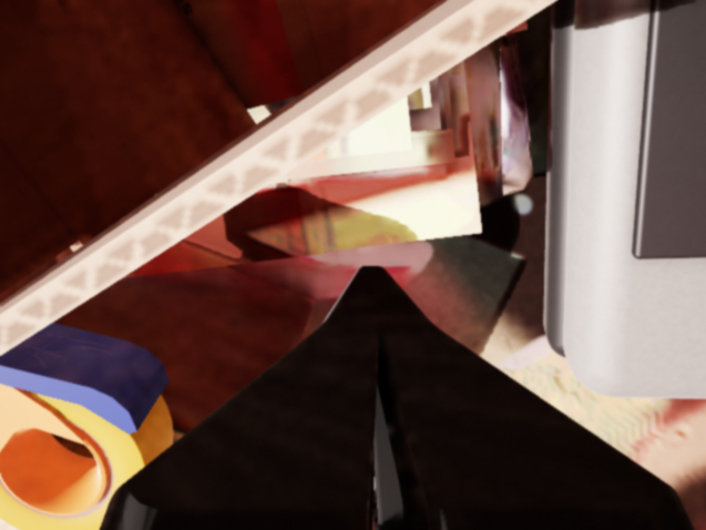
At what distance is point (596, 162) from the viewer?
477 millimetres

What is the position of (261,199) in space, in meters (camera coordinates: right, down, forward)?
(-0.081, -0.058, 0.586)

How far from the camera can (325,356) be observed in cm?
7.6

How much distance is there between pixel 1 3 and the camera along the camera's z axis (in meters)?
0.263

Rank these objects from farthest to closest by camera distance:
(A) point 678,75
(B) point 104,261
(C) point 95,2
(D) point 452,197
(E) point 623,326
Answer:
1. (D) point 452,197
2. (E) point 623,326
3. (A) point 678,75
4. (C) point 95,2
5. (B) point 104,261

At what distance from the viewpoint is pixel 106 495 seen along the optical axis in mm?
461

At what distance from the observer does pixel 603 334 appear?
0.518m

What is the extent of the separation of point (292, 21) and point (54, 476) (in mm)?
361

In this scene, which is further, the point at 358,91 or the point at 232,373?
the point at 232,373

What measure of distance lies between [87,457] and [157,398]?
9.4cm

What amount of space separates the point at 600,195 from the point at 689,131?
0.071 metres

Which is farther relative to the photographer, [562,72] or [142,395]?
[562,72]

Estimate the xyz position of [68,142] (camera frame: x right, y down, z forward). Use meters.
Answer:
(-0.108, -0.047, 0.255)

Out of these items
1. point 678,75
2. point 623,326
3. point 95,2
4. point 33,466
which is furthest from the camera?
point 623,326

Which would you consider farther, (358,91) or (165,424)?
(165,424)

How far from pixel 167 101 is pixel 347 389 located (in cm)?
32.2

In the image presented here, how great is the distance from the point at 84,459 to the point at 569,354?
39.3cm

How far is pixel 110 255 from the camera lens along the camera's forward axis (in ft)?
0.271

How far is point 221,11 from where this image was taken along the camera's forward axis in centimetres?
45.0

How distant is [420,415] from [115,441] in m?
0.426

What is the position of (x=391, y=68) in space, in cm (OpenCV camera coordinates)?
(0.4, -2.1, 7.1)

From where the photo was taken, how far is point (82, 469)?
0.491 m

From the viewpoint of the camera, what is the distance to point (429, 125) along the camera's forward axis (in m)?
0.503
